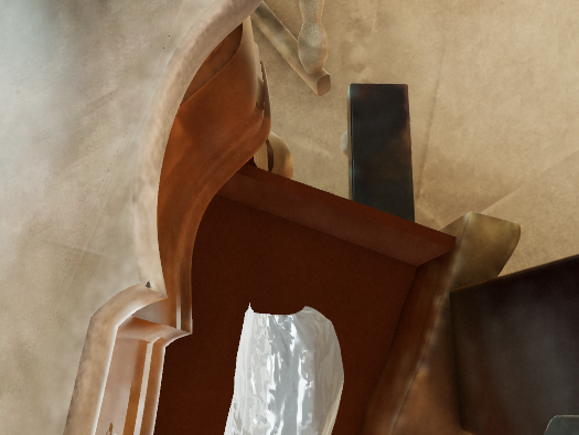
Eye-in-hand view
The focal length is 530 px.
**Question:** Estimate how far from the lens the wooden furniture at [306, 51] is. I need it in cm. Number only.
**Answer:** 66.5

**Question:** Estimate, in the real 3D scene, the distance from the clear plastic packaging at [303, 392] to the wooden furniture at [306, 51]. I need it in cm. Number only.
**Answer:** 47.5

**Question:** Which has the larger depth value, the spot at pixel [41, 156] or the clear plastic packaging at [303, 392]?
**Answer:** clear plastic packaging at [303, 392]

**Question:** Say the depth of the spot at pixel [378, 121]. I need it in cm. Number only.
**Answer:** 64.0

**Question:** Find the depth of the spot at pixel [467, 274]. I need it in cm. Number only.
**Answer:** 31.2

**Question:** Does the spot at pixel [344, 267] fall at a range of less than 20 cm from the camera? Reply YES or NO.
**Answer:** NO.

